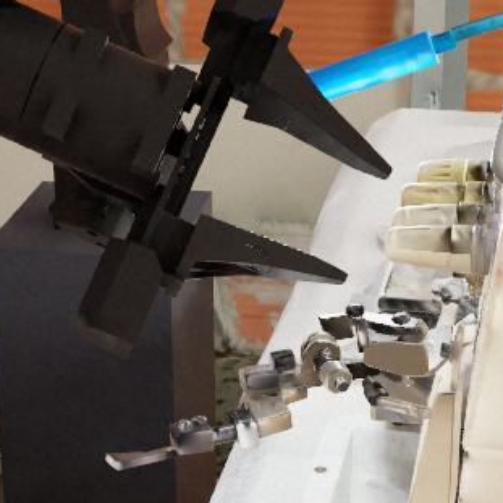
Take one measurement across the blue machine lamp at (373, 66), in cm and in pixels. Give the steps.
Real span ≈ 1.7 cm
Opposite edges: (368, 52), (379, 83)
Apparent span = √((379 - 368)² + (83 - 52)²) = 33 px
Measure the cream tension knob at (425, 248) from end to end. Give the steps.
Real span ≈ 2.8 cm
Opposite edges: (384, 248), (449, 248)
Apparent span = 449 - 384 = 65 px
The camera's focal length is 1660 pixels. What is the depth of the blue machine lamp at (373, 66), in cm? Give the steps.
Depth = focal length · real span / apparent span = 1660 · 1.7 / 33 = 85.5 cm
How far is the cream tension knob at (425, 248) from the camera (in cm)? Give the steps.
Depth = focal length · real span / apparent span = 1660 · 2.8 / 65 = 71.5 cm
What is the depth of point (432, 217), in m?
0.74
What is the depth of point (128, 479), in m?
1.27
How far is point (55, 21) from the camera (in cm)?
71.8
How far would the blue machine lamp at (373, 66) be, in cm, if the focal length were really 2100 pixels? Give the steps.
Depth = focal length · real span / apparent span = 2100 · 1.7 / 33 = 108.2 cm
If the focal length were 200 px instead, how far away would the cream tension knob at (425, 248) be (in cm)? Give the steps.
Depth = focal length · real span / apparent span = 200 · 2.8 / 65 = 8.6 cm
